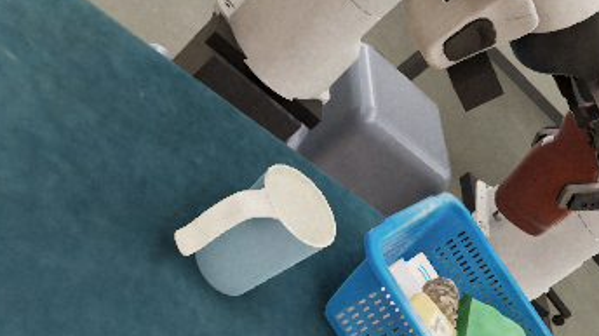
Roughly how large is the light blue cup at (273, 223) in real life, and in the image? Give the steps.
Physical span ~ 12.6 cm
Edge pixels: (200, 273), (320, 192)
Span in pixels = sqrt((320 - 200)**2 + (273 - 192)**2) = 145 px
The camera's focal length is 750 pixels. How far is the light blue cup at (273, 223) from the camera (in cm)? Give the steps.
Depth = focal length * physical span / span in pixels = 750 * 12.6 / 145 = 65.2 cm
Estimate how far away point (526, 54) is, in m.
0.464
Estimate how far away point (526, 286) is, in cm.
111.8
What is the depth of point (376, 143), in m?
1.074
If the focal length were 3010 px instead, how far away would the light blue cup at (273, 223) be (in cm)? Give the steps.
Depth = focal length * physical span / span in pixels = 3010 * 12.6 / 145 = 261.6 cm
